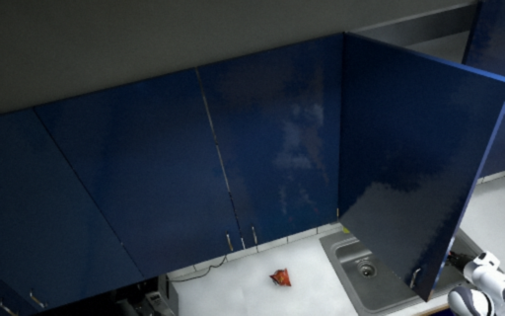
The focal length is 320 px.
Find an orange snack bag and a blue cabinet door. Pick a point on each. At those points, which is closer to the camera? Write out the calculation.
Orange snack bag: pixel (279, 275), depth ≈ 182.1 cm
Blue cabinet door: pixel (191, 219), depth ≈ 121.1 cm
Compare the depths: 121.1 < 182.1
Answer: blue cabinet door
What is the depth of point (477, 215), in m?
2.020
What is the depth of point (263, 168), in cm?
114.8
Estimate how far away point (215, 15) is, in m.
0.829
